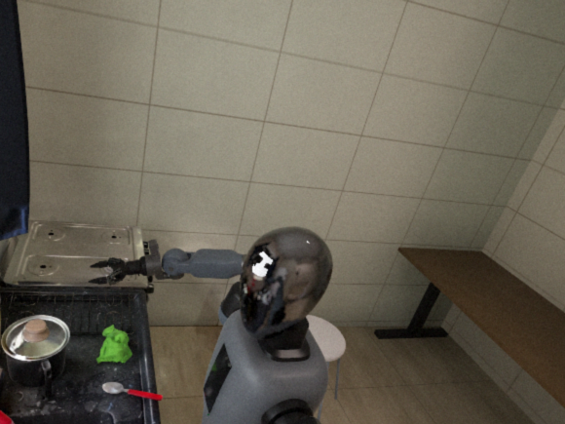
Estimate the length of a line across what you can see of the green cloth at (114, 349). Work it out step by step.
Real span ≈ 10.6 cm
Edge pixels: (114, 328), (114, 362)
Span in pixels = 362 - 328 = 34 px
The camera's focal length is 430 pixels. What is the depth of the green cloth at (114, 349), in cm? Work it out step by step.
Depth = focal length × real span / span in pixels = 430 × 10.6 / 34 = 134.1 cm
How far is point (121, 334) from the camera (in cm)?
135.6
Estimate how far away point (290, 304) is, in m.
0.79
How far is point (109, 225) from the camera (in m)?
2.05
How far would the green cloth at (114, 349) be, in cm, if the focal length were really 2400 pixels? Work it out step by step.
Depth = focal length × real span / span in pixels = 2400 × 10.6 / 34 = 748.2 cm
